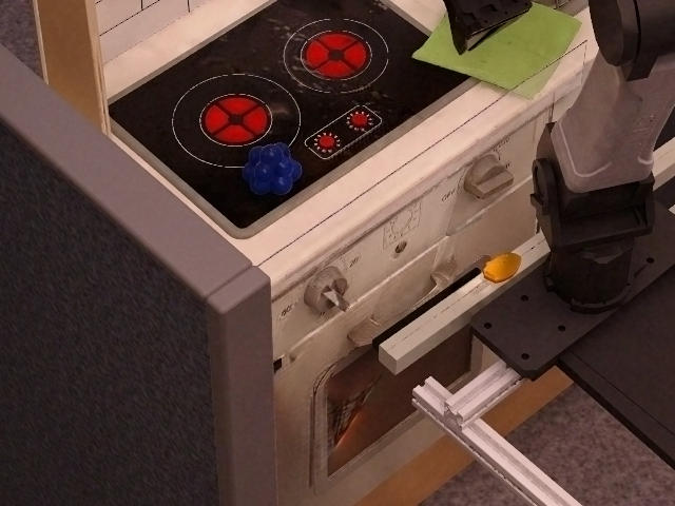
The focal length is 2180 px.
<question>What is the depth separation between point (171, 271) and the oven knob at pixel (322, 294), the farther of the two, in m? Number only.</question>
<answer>0.4</answer>
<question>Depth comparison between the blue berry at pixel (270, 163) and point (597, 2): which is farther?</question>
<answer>blue berry at pixel (270, 163)</answer>
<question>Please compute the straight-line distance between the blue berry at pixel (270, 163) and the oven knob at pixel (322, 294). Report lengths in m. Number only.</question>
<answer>0.1</answer>
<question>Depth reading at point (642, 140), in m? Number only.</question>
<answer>1.5</answer>
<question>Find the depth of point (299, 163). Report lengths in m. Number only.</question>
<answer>1.8</answer>
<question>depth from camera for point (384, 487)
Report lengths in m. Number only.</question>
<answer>2.3</answer>
